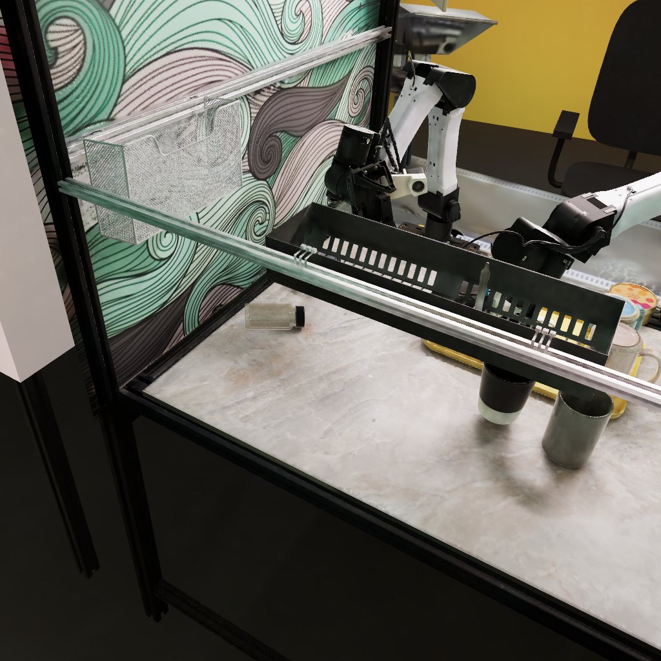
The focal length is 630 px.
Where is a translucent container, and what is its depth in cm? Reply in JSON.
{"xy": [272, 314], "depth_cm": 120.2}
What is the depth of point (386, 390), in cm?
111.4
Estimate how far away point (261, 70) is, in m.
1.183
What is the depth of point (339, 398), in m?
1.092
